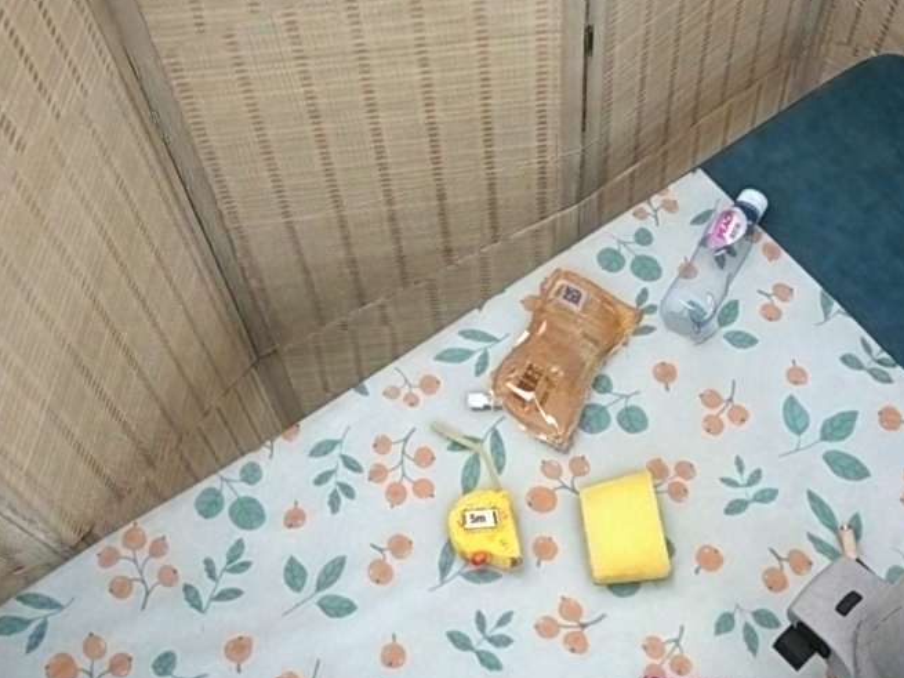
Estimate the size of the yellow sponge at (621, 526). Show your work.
Actual span ≈ 9.4 cm
Opposite edges: (612, 480), (633, 582)
Span in the image = √((633 - 612)² + (582 - 480)²) = 104 px
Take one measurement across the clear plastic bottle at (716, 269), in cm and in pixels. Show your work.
Actual span ≈ 5.0 cm
Opposite edges: (692, 255), (733, 280)
Span in the image = √((733 - 692)² + (280 - 255)²) = 48 px
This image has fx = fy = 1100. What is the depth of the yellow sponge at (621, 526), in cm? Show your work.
Distance = focal length · actual span / span in the image = 1100 · 9.4 / 104 = 99.4 cm
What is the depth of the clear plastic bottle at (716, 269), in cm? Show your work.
Distance = focal length · actual span / span in the image = 1100 · 5.0 / 48 = 114.6 cm
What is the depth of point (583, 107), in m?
1.297
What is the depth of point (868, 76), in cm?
133.9
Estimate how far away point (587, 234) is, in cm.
152.2
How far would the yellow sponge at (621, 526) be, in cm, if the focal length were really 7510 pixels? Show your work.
Distance = focal length · actual span / span in the image = 7510 · 9.4 / 104 = 678.8 cm
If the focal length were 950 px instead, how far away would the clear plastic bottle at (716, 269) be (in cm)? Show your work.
Distance = focal length · actual span / span in the image = 950 · 5.0 / 48 = 99.0 cm
